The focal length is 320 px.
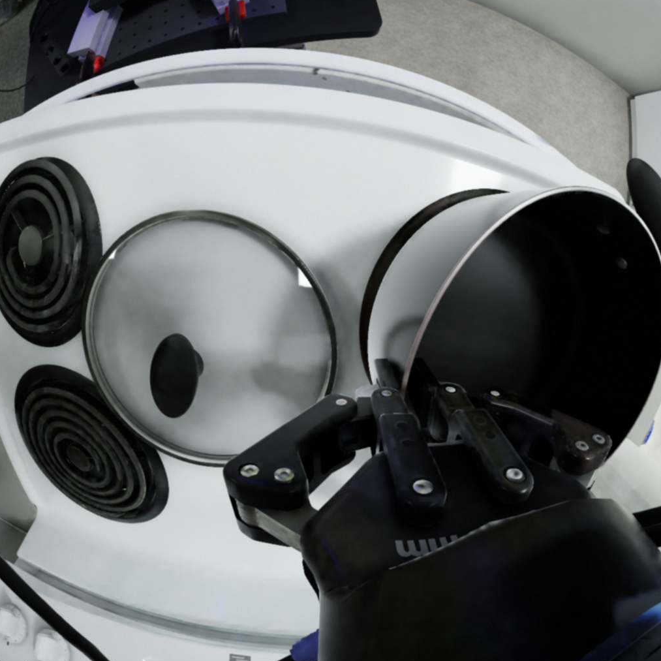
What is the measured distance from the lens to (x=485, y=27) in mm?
838

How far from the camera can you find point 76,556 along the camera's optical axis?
0.287m

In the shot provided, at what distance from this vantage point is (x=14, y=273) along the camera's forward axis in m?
0.207

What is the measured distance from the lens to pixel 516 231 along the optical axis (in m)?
0.224

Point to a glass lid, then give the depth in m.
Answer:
[196, 301], 0.216 m

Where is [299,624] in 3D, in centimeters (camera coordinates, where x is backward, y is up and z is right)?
(-29.6, -38.0, -4.0)

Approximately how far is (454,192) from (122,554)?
59.9 cm

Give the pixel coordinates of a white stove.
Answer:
(285, 57)

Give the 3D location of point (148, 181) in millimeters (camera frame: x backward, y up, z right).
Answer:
(-210, 118, -144)

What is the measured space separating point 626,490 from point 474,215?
0.452 m

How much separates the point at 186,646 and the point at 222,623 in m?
0.068

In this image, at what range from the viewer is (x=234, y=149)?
0.209 metres

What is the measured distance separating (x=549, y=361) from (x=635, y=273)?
0.127 m

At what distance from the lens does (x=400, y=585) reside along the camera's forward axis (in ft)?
0.118

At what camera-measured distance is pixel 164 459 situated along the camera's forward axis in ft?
0.949

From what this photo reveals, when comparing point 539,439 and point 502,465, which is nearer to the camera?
point 502,465

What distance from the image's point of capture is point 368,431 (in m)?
0.120

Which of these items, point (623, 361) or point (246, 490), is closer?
point (246, 490)

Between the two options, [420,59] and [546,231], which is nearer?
[546,231]
